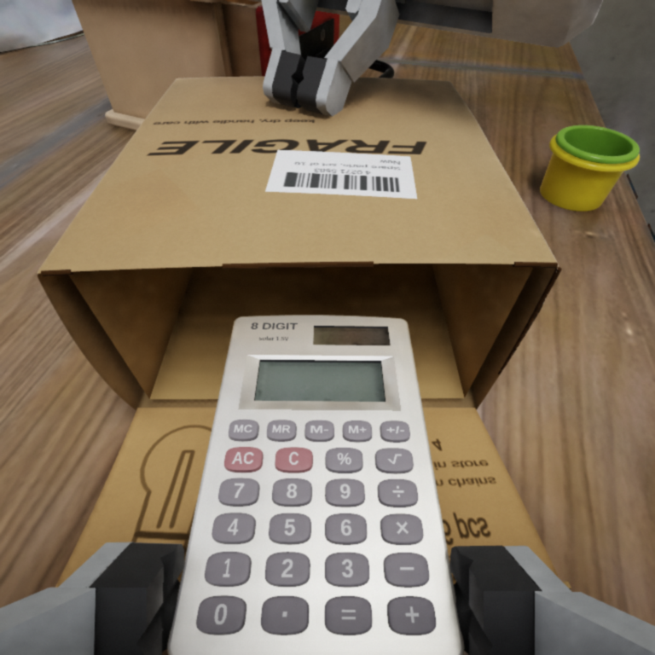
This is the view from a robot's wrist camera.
From where this photo was taken, how far away is the small cup near <594, 142>? Round it. Tell me briefly. 0.28m.
In this picture, the small cup near <594, 142> is left of the gripper or right? Tell me briefly. Right for the small cup near <594, 142>.
Along the tool's up/down axis, how far is the small cup near <594, 142> from the gripper's pointing line? Round it. Tell me briefly. Move 0.19m up.
